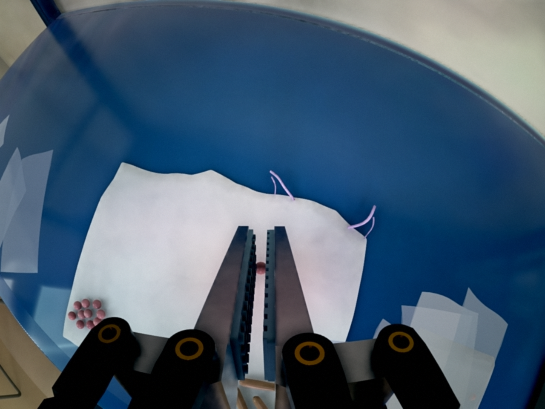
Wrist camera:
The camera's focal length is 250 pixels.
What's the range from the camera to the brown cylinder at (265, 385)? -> 4.4 inches
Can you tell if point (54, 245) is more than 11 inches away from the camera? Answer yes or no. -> no
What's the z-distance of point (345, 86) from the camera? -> 7.2 inches
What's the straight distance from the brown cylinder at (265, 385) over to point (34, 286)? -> 7.5 inches
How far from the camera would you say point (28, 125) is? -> 7.1 inches
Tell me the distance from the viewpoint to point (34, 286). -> 5.1 inches
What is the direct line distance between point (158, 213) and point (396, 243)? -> 5.9 inches
